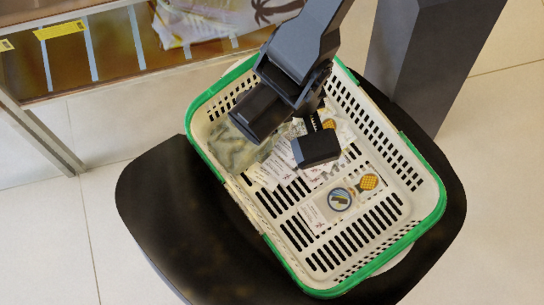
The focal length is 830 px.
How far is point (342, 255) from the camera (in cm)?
148.3
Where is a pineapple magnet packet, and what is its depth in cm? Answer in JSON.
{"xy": [367, 190], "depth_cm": 149.9}
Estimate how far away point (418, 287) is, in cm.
185.5
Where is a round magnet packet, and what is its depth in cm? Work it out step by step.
Location: (322, 204)
Edges: (305, 221), (351, 191)
Span in the image = √((351 − 305)² + (221 − 191)²) = 55 px
True span ≈ 9.9 cm
Depth = focal length × true span ÷ span in the image = 830 × 9.9 ÷ 55 = 149.4 cm
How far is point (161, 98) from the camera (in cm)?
206.1
